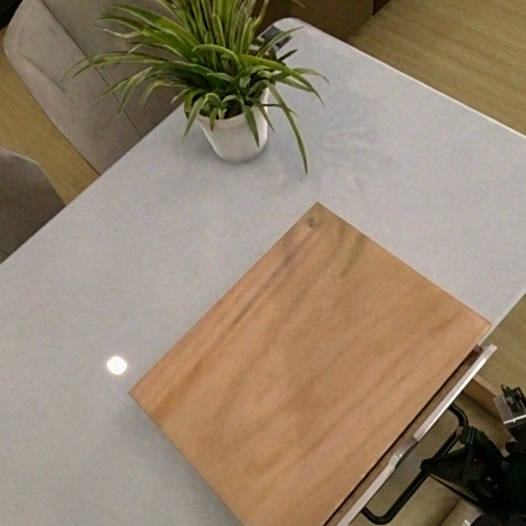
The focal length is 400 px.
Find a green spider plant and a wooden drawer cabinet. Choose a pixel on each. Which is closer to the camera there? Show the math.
Green spider plant: at (238, 106), depth ~ 74.6 cm
Wooden drawer cabinet: at (380, 381), depth ~ 44.8 cm
Compare the depths: 44.8 < 74.6
Closer to the camera: wooden drawer cabinet
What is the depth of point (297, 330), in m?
0.483
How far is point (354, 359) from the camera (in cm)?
46.1
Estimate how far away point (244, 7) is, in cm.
61.2
